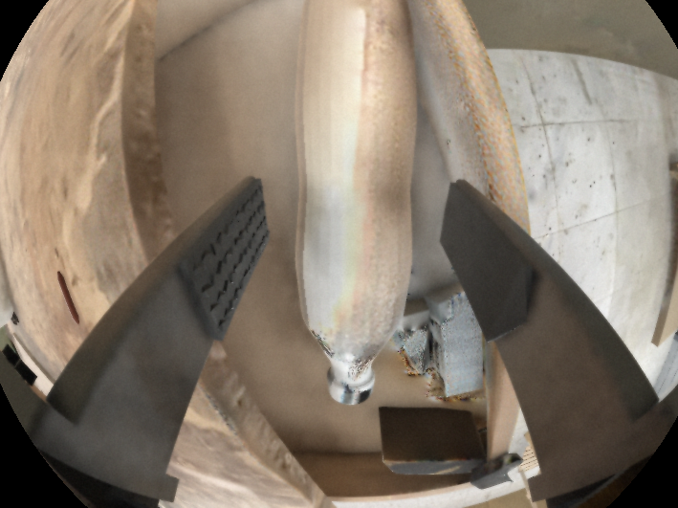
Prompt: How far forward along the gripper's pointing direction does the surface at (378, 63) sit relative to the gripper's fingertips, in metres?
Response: Approximately 0.024 metres.

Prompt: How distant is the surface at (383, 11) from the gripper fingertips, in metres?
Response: Approximately 0.087 metres.

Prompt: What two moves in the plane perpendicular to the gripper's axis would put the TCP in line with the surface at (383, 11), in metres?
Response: Right 0.012 metres and up 0.079 metres.

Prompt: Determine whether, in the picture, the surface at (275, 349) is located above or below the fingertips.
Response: Below.

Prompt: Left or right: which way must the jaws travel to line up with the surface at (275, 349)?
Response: Left.

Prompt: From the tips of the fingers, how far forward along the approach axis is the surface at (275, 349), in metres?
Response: Approximately 0.026 metres.

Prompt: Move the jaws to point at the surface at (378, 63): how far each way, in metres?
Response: Right 0.009 metres and up 0.053 metres.

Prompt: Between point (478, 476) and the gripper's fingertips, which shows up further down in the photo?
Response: Point (478, 476).

